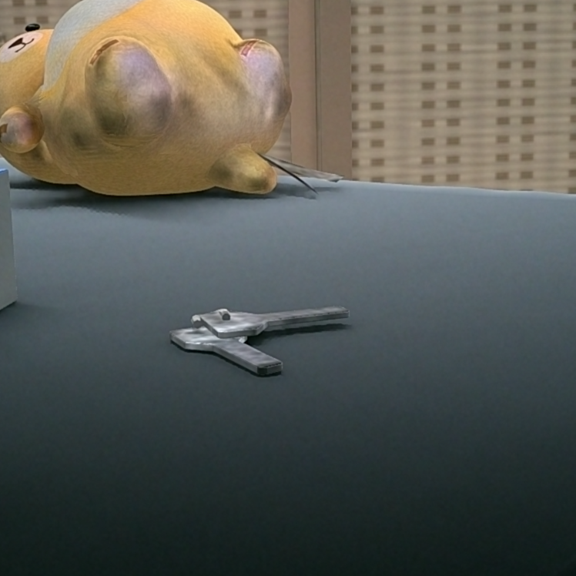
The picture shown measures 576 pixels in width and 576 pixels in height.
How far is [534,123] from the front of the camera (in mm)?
1076

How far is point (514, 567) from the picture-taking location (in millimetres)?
168

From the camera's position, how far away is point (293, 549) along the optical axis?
0.576 ft

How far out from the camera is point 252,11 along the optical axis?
1060mm

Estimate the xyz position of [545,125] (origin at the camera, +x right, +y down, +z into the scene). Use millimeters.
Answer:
(241, -152, 1078)

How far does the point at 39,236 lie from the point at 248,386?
25.2 cm

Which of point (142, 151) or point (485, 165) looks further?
point (485, 165)

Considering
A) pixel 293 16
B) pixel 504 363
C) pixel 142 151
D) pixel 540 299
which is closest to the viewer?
pixel 504 363

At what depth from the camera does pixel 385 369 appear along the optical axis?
10.79 inches

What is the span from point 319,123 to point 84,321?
73.3cm

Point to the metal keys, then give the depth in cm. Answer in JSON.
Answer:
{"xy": [234, 327], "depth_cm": 29.8}

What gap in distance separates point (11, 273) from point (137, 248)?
0.106 m

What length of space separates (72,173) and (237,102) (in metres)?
0.093

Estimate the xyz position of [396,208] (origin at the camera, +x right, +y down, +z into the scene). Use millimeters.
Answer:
(52, -39, 556)

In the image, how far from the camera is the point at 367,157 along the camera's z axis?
1.056 metres

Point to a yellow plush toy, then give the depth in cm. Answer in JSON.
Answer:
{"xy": [157, 95], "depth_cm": 54.2}

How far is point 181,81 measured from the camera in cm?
56.0

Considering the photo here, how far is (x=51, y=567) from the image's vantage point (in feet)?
0.560

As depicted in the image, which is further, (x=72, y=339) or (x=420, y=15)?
(x=420, y=15)
